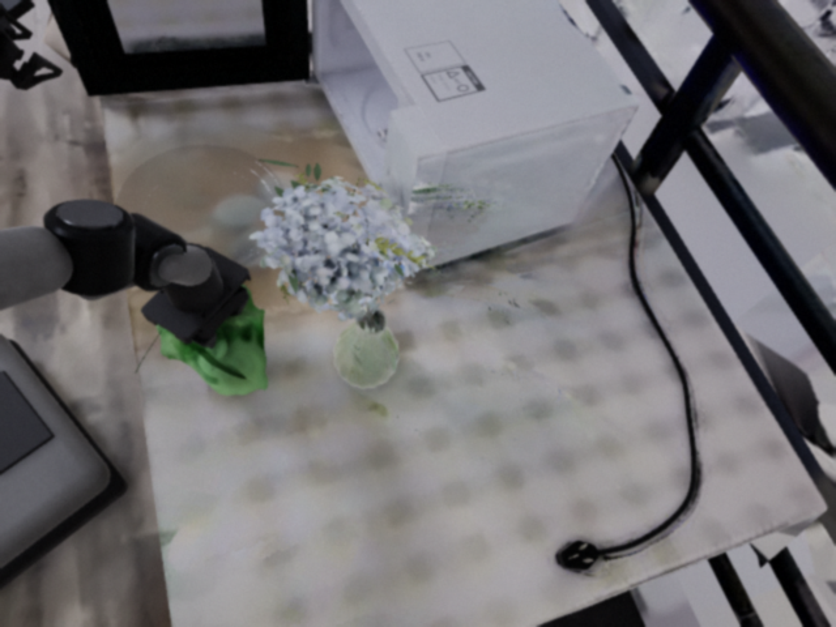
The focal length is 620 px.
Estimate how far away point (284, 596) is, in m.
0.69
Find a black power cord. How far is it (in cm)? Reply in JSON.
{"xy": [579, 561], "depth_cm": 73.6}
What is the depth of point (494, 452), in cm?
80.4
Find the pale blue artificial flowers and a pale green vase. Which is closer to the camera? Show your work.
Pale blue artificial flowers: at (293, 231), depth ≈ 54.4 cm
Pale green vase: at (363, 359), depth ≈ 74.7 cm
Comparison: 54.4 < 74.7
Closer: pale blue artificial flowers
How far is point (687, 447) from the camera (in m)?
0.84
